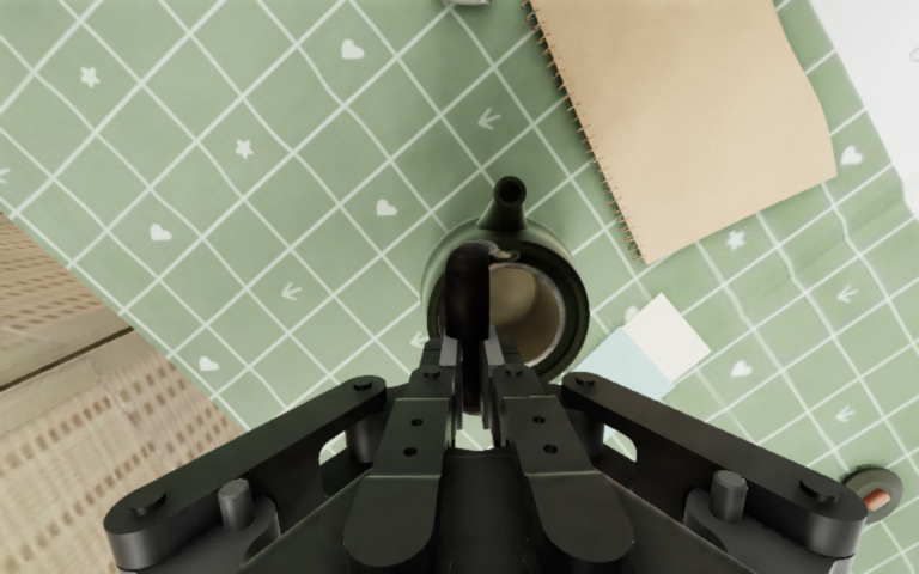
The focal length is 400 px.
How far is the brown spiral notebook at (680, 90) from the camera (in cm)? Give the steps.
Physical size: about 14.0 cm
Endpoints: (585, 133), (788, 43)
Apparent size = sqrt((788 - 585)^2 + (133 - 43)^2) = 222 px
Distance from the camera = focal length * physical size / apparent size = 400 * 14.0 / 222 = 25.2 cm
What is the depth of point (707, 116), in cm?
27.3
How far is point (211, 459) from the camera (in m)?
0.078
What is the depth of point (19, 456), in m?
0.292
